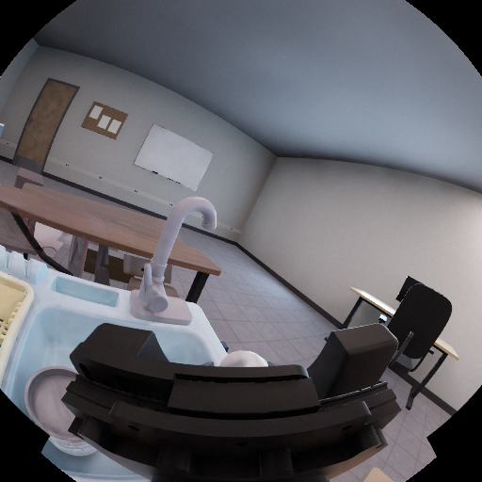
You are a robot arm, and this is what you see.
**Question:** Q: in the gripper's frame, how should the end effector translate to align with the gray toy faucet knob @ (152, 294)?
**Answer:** 0.092 m to the left, then 0.026 m up.

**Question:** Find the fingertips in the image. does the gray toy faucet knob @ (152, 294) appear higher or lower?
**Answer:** Higher.

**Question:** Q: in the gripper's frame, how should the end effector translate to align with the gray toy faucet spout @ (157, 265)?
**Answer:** 0.098 m to the left, then 0.044 m up.

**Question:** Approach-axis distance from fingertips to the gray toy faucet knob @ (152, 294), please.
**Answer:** 0.068 m.

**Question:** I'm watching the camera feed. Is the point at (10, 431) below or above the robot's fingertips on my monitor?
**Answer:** Below.

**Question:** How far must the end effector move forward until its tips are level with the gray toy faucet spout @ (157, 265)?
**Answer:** 0.105 m.

